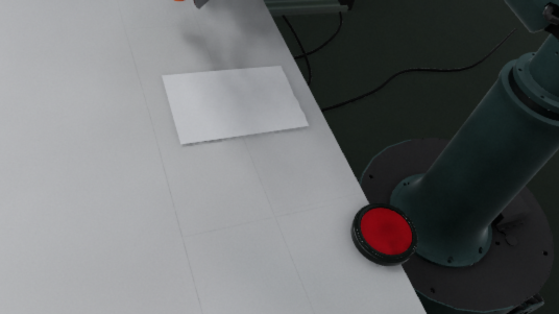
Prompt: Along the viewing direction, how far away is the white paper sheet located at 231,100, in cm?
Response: 55.0 centimeters.

